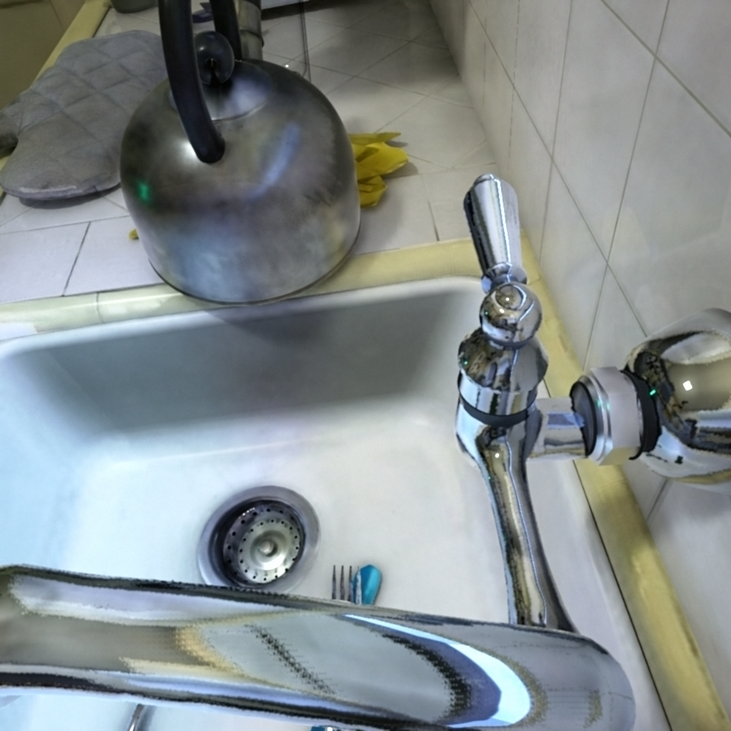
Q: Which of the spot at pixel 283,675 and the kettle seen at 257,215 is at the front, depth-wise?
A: Depth-wise, of the spot at pixel 283,675 and the kettle seen at 257,215, the nearer is the spot at pixel 283,675.
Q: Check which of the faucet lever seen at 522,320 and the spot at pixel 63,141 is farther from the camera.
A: Of the faucet lever seen at 522,320 and the spot at pixel 63,141, the more distant from the viewpoint is the spot at pixel 63,141.
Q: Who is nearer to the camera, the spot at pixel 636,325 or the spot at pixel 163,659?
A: Between the spot at pixel 163,659 and the spot at pixel 636,325, the nearer to the camera turns out to be the spot at pixel 163,659.
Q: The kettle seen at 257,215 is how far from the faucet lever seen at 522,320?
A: The segment joining the faucet lever seen at 522,320 and the kettle seen at 257,215 has a length of 28.5cm.
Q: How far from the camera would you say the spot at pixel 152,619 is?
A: The camera's distance to the spot at pixel 152,619 comes out to 12.9cm.
